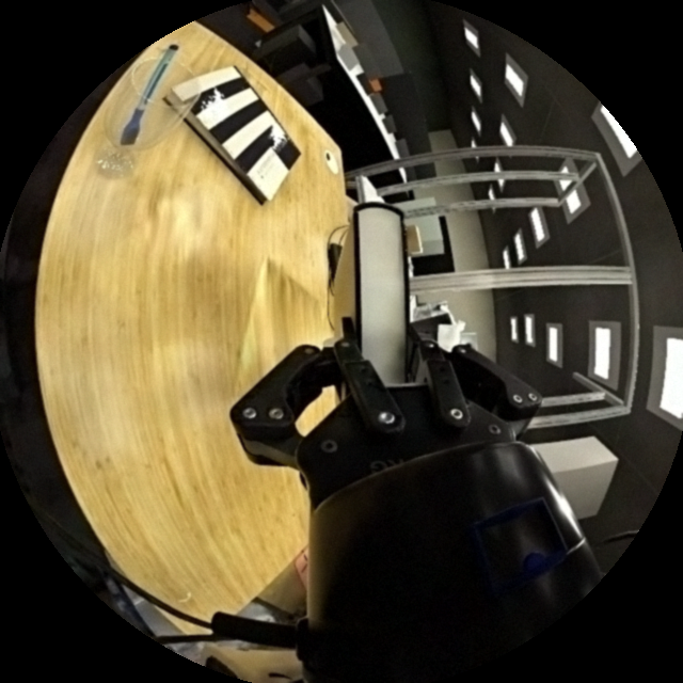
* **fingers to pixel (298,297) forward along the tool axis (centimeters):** 32
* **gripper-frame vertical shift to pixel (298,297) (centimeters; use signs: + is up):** -8
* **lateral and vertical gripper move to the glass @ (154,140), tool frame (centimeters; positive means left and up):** +19, +18
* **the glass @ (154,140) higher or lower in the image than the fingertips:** higher
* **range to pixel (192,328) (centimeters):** 27
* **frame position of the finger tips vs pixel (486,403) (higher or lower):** higher
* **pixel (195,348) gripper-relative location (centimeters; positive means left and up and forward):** +21, -7, +9
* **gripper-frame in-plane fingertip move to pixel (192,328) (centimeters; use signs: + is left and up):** +21, -4
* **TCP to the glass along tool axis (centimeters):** 5
